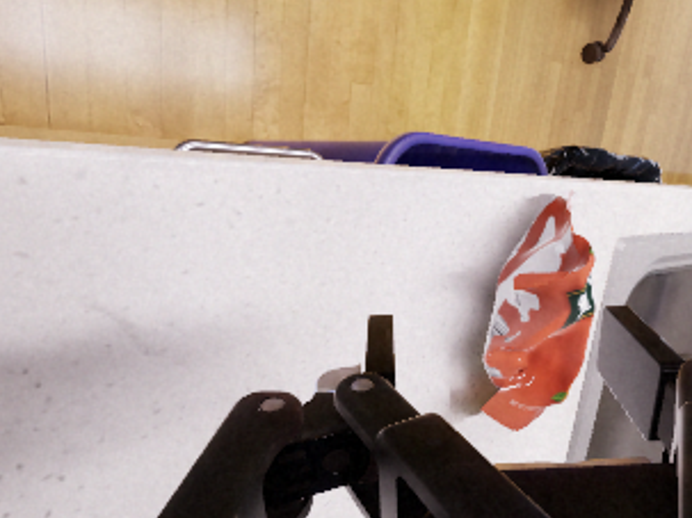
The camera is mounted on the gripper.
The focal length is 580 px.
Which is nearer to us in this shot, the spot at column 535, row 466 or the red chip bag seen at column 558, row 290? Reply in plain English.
It looks like the spot at column 535, row 466 is nearer.

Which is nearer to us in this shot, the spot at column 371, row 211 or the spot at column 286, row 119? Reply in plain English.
It looks like the spot at column 371, row 211 is nearer.

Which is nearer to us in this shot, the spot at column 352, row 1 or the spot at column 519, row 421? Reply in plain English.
It looks like the spot at column 519, row 421 is nearer.

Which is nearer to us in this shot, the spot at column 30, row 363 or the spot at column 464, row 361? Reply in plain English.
It looks like the spot at column 30, row 363 is nearer.

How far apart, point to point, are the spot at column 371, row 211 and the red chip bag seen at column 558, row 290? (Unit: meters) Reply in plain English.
Somewhere around 0.106m.

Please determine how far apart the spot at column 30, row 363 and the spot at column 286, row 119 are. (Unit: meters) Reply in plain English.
Looks like 1.067m.

